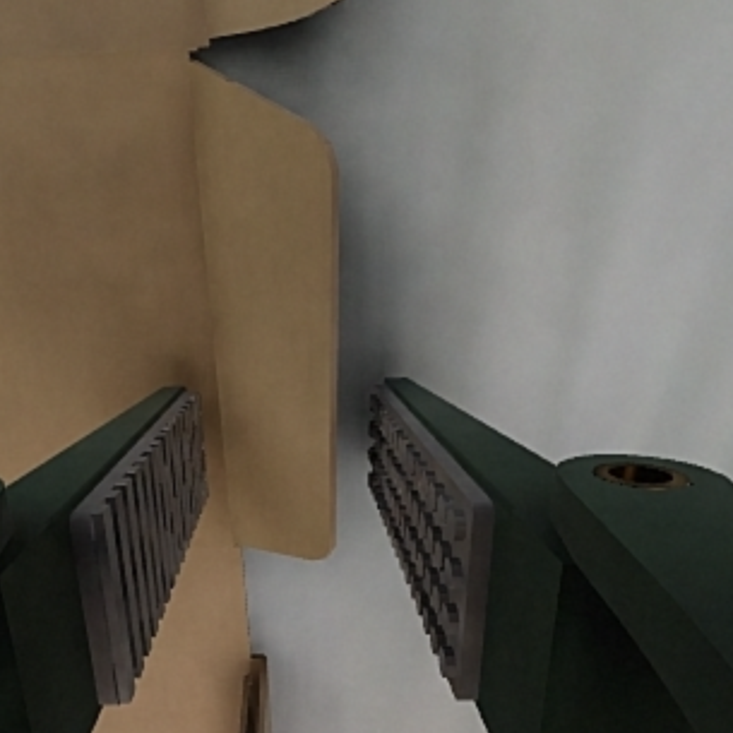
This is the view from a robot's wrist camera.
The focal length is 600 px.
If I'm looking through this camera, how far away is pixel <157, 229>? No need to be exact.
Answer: It's roughly 0.11 metres from the lens.
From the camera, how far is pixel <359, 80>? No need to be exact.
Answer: Pixel <359, 80> sits about 0.12 metres away.
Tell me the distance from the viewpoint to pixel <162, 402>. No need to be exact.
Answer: Roughly 0.10 metres.
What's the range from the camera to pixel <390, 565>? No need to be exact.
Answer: It's about 0.15 metres away.
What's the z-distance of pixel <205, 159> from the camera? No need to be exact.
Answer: 0.11 metres or so.
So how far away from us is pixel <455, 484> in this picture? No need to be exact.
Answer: Somewhere near 0.06 metres.
